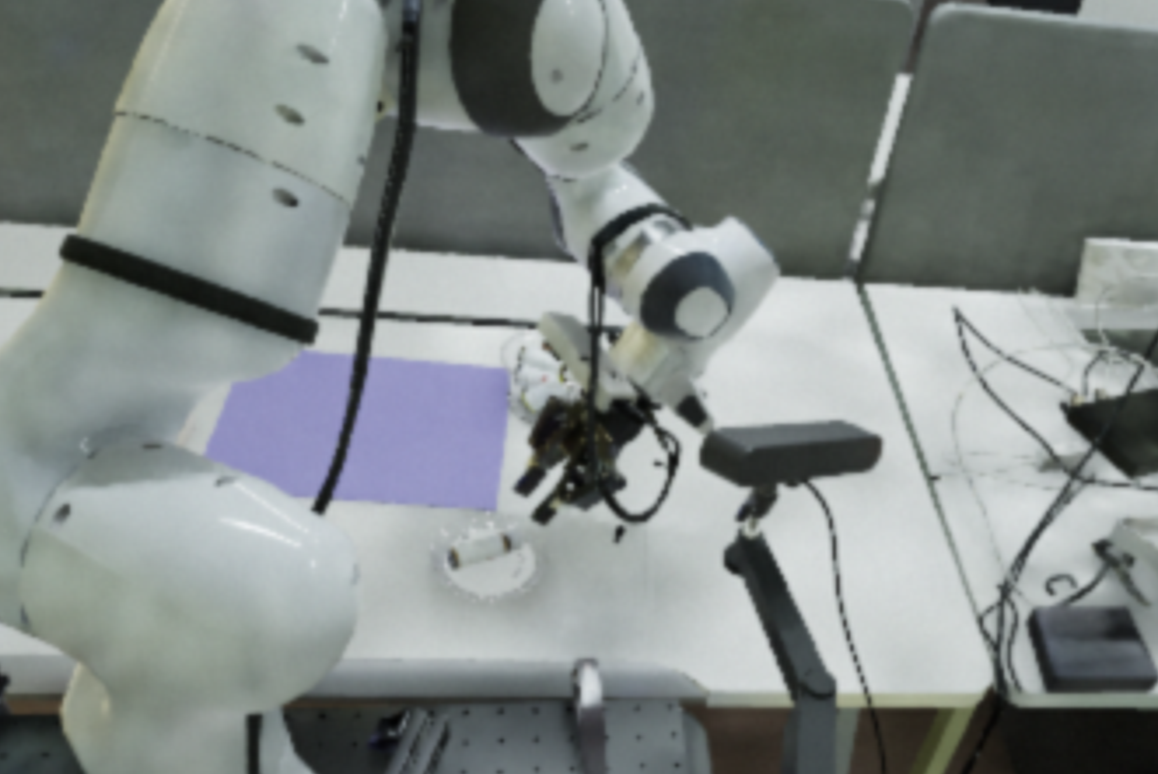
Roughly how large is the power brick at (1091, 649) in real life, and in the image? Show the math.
True size ≈ 12.2 cm
Edges: (1032, 649), (1146, 649)
Apparent size = 1146 − 1032 = 114 px
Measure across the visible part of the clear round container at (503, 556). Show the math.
True size ≈ 12.4 cm
Edges: (431, 556), (549, 556)
Apparent size = 549 − 431 = 118 px
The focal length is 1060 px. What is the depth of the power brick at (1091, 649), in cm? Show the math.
Distance = focal length × true size ÷ apparent size = 1060 × 12.2 ÷ 114 = 113.4 cm
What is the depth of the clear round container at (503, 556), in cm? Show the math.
Distance = focal length × true size ÷ apparent size = 1060 × 12.4 ÷ 118 = 111.4 cm
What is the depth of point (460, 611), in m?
1.069
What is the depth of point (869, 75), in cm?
143.3
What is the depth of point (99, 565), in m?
0.461
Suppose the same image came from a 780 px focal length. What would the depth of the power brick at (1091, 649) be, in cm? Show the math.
Distance = focal length × true size ÷ apparent size = 780 × 12.2 ÷ 114 = 83.5 cm
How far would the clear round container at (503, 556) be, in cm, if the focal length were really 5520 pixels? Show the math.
Distance = focal length × true size ÷ apparent size = 5520 × 12.4 ÷ 118 = 580.1 cm
